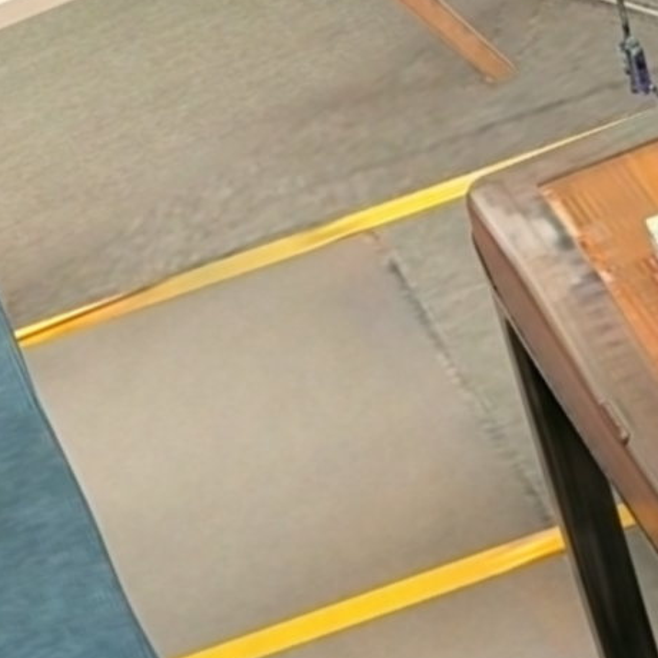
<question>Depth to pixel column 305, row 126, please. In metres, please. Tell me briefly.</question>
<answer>It's roughly 6.31 meters from the lens.</answer>
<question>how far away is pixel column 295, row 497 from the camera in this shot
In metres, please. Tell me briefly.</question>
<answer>Around 5.62 meters.</answer>
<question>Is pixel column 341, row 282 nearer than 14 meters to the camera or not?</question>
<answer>yes</answer>
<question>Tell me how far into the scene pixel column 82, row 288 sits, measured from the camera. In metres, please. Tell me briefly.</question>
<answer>Somewhere near 6.12 meters.</answer>
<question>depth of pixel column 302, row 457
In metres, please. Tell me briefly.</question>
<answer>It's 5.68 meters away.</answer>
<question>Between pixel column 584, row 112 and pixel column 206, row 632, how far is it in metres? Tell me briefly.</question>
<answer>They're about 1.09 meters apart.</answer>
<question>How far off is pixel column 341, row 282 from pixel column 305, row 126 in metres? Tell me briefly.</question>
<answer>0.40 meters</answer>
